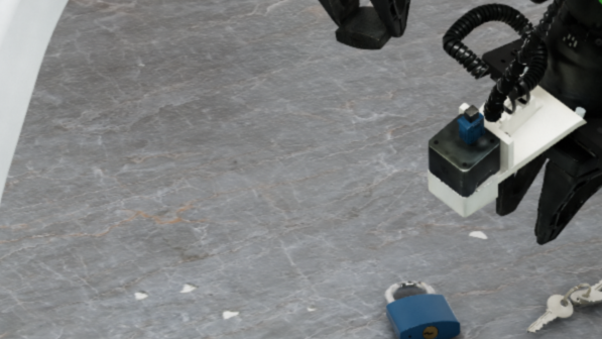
<question>Tell me how far into the scene the blue padlock at <419, 322> sits, measured from the camera. Report lengths in metres. No need to be exact.</question>
<answer>2.4 m</answer>
<question>What's the camera's distance to pixel <350, 279>? Report lengths in metres. No need to be exact.</question>
<answer>2.5 m</answer>
<question>Out of pixel <78, 5> and pixel <392, 18>, which is closer in?</question>
<answer>pixel <392, 18></answer>
<question>How far would I have to move to get from pixel <392, 18> to the blue padlock at <419, 322> in a straight line? Report lengths in metres. No need to be exact.</question>
<answer>0.2 m</answer>
<question>Pixel <537, 82> is how far from the camera? Report lengths in metres. No need to be exact.</question>
<answer>2.3 m</answer>
<question>distance from pixel <359, 21> to pixel <78, 5>? Report lengths in metres. No need to be exact.</question>
<answer>0.4 m</answer>
<question>How far away does pixel <16, 105> sit from the point where this was shot? Report lengths in metres. No need to be exact.</question>
<answer>2.2 m</answer>
